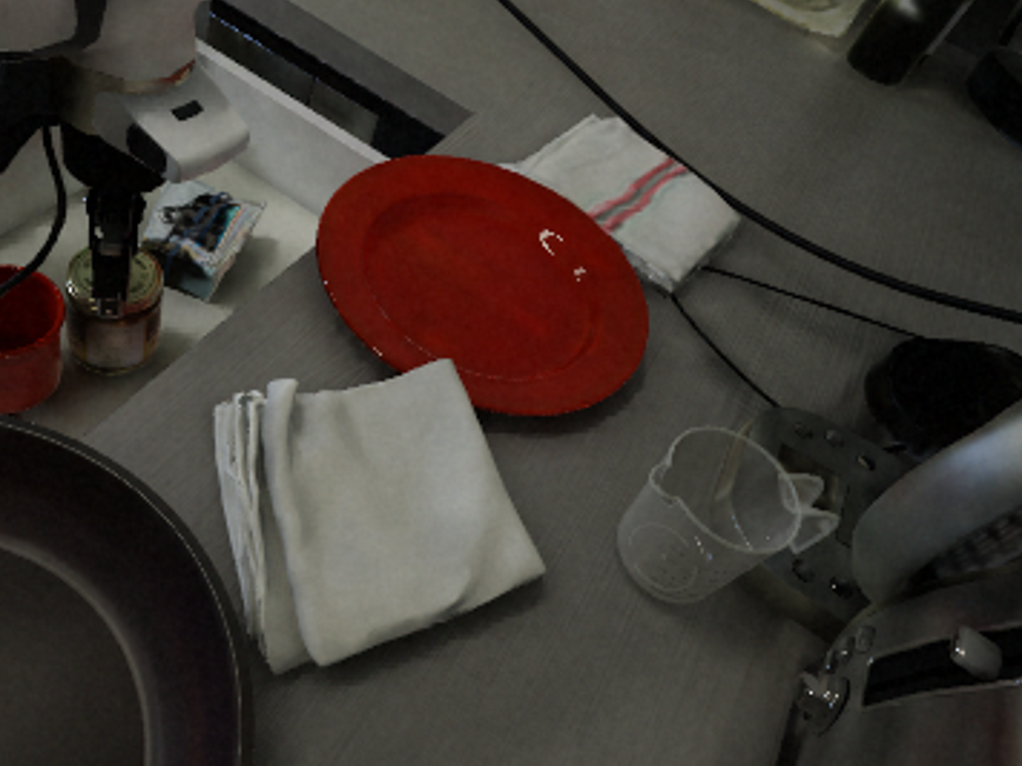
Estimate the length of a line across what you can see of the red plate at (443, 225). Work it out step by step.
True size ~ 25.4 cm
Edges: (324, 211), (642, 357)
Size in pixels = sqrt((642 - 324)**2 + (357 - 211)**2) = 350 px
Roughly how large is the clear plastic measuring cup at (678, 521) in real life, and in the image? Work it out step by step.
True size ~ 10.8 cm
Edges: (618, 550), (786, 471)
Size in pixels = sqrt((786 - 618)**2 + (550 - 471)**2) = 186 px
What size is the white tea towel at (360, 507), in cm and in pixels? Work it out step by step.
True size ~ 13.8 cm
Edges: (317, 393), (407, 633)
Size in pixels = sqrt((407 - 317)**2 + (633 - 393)**2) = 256 px
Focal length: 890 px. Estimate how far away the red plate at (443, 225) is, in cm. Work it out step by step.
Distance from the camera = focal length * true size / size in pixels = 890 * 25.4 / 350 = 64.6 cm
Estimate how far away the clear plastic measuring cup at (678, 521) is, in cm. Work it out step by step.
Distance from the camera = focal length * true size / size in pixels = 890 * 10.8 / 186 = 51.7 cm
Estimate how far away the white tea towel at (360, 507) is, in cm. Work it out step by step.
Distance from the camera = focal length * true size / size in pixels = 890 * 13.8 / 256 = 48.0 cm
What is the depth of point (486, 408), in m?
0.58
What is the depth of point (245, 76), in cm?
89.7
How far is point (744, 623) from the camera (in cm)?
55.3
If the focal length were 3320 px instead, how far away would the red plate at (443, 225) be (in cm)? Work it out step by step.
Distance from the camera = focal length * true size / size in pixels = 3320 * 25.4 / 350 = 240.9 cm
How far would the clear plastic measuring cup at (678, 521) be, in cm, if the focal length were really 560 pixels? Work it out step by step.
Distance from the camera = focal length * true size / size in pixels = 560 * 10.8 / 186 = 32.5 cm
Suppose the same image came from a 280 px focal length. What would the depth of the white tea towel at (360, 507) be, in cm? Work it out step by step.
Distance from the camera = focal length * true size / size in pixels = 280 * 13.8 / 256 = 15.1 cm
